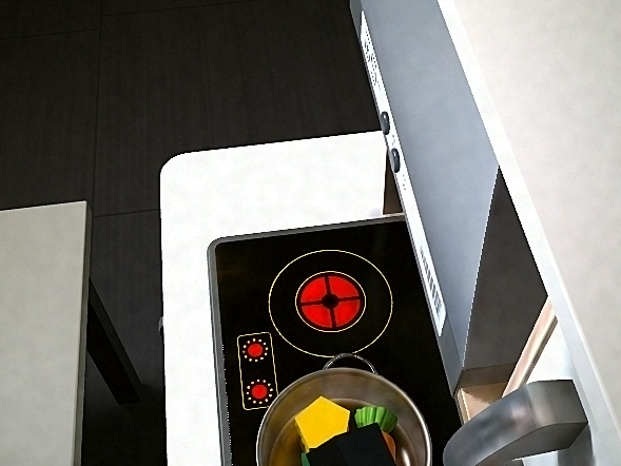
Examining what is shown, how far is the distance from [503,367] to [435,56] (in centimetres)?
16.2

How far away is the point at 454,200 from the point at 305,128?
48.01 inches

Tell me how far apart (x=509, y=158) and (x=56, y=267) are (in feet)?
2.302

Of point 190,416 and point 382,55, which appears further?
point 190,416

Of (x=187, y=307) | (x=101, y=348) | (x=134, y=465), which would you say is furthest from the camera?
(x=134, y=465)

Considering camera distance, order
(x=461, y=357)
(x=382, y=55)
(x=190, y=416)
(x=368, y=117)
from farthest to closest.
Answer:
(x=368, y=117), (x=190, y=416), (x=382, y=55), (x=461, y=357)

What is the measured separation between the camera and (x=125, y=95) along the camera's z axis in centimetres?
160.4

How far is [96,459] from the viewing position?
1139mm

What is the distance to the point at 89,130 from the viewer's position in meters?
1.546

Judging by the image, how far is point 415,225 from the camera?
0.359 meters

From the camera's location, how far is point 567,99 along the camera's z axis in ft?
0.750

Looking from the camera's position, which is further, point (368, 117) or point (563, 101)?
point (368, 117)

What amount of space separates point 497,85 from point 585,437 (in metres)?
0.107

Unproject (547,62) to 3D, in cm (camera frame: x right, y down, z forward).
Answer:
(7.6, -5.4, 23.8)

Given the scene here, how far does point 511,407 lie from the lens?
20.8 centimetres

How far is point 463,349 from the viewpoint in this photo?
30.6 cm

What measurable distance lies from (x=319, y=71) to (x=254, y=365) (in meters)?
1.124

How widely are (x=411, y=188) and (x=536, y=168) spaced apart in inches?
5.76

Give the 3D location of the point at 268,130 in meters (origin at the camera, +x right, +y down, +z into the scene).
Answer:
(-0.087, -0.211, 1.535)

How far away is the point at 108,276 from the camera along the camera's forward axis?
1.333 meters

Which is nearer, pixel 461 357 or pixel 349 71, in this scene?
pixel 461 357

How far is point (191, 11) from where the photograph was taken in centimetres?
176.6

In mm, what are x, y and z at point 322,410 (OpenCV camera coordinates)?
(8, 130, 544)
